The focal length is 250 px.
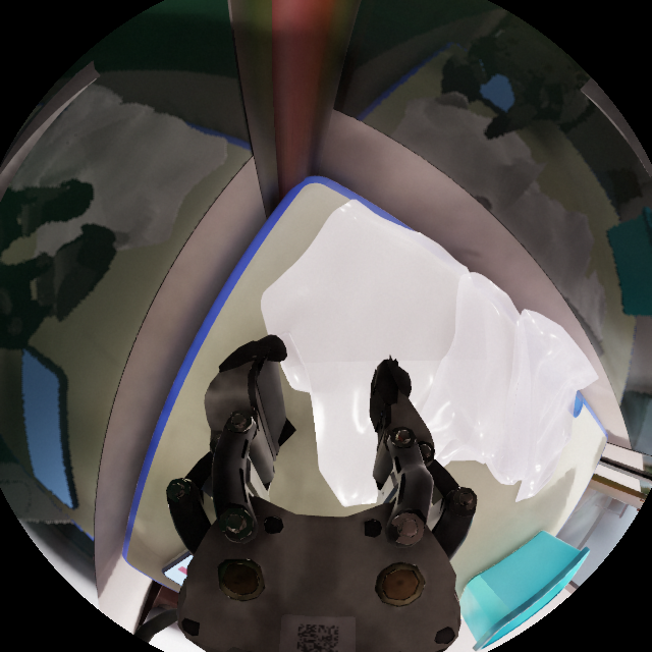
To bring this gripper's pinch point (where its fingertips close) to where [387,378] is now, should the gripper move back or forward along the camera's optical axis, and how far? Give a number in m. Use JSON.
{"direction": "back", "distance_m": 0.018}

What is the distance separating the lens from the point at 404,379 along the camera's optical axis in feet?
0.336

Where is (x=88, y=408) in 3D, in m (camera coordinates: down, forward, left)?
(0.034, 0.067, 0.100)

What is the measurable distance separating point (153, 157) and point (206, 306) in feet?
0.397

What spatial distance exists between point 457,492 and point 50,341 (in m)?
0.134

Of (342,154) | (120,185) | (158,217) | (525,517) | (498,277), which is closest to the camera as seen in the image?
(120,185)

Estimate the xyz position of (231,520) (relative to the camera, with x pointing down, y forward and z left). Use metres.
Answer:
(0.047, 0.045, 0.023)

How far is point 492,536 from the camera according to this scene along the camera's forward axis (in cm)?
17.7

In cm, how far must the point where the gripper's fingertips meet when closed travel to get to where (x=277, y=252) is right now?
8.2

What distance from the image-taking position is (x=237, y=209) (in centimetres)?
12.2

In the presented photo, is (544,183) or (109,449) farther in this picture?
(109,449)

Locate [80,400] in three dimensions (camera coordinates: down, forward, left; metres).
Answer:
(0.029, 0.062, 0.096)

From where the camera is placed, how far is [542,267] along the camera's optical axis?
0.118 m

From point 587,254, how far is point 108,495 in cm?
33.7

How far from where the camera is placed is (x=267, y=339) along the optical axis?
0.100 metres

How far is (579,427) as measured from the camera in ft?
0.647

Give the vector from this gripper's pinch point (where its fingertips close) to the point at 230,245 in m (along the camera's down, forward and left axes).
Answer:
(-0.073, 0.014, 0.061)

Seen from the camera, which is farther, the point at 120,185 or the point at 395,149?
the point at 395,149

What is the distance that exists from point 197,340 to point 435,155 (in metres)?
0.179

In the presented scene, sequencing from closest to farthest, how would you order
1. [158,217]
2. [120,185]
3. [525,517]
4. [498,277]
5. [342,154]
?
[120,185] < [158,217] < [342,154] < [498,277] < [525,517]

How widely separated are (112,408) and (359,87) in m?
0.198

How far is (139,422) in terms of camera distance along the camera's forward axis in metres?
0.125

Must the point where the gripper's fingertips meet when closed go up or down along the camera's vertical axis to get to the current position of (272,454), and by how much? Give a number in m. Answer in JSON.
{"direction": "down", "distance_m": 0.036}

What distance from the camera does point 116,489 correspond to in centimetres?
11.1

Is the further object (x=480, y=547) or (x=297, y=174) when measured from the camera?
(x=480, y=547)

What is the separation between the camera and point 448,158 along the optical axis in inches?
3.86

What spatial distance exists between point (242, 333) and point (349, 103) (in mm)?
149
